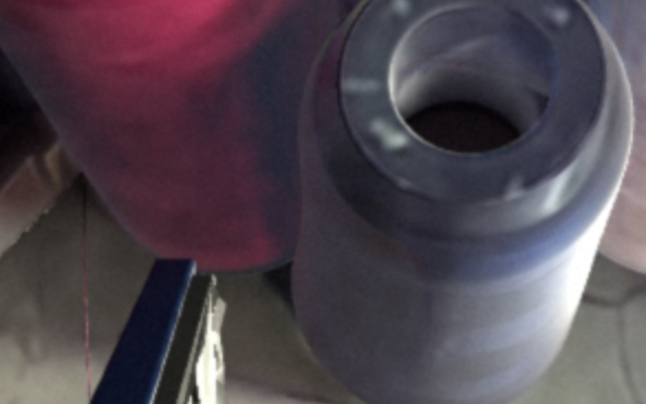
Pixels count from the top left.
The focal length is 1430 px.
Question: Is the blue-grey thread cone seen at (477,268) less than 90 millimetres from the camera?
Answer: no

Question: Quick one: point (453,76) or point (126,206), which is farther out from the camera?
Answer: point (126,206)

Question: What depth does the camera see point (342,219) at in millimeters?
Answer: 157 millimetres

